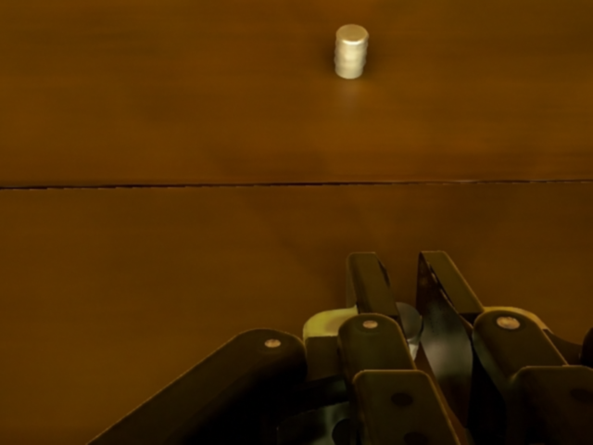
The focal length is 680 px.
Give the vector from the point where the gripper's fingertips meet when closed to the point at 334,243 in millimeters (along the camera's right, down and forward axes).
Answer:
(-14, -11, 26)

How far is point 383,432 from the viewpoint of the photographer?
0.088 metres

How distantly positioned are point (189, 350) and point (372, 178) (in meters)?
0.082

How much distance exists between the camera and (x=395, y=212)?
0.674 feet

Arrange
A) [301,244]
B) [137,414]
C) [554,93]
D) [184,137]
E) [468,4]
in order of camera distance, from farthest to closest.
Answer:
[468,4] > [554,93] > [184,137] > [301,244] > [137,414]

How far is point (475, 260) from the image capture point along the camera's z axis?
194 mm

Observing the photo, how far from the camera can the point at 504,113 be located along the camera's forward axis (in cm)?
24.0

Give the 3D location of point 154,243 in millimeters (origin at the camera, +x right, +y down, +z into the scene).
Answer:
(-41, 6, 195)

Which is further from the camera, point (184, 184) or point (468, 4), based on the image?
point (468, 4)

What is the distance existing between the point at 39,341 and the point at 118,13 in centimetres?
15.4

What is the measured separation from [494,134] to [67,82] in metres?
0.152

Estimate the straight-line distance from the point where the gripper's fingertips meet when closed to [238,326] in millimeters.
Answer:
41

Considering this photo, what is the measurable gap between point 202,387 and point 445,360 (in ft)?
0.197

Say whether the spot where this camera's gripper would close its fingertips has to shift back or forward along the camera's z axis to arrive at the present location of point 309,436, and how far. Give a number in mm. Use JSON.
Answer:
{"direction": "back", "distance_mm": 55}

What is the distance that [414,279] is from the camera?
189mm

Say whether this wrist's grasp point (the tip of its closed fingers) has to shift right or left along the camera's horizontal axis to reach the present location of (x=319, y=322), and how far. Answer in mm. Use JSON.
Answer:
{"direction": "left", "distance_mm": 20}

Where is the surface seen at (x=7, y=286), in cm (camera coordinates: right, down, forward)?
(-7.8, 1.7, 18.4)

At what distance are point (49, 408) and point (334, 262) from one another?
0.270ft

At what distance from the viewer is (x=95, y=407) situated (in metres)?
0.162

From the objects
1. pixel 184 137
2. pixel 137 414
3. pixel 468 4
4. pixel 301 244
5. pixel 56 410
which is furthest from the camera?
pixel 468 4

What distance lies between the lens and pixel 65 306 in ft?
0.592

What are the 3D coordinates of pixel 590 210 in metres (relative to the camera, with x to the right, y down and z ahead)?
(0.090, -0.004, 0.208)

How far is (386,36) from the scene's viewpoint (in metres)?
0.270

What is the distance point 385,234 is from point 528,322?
0.255 feet

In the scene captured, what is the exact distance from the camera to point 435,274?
0.502ft

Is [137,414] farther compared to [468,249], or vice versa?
[468,249]

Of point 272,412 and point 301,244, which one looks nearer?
point 272,412
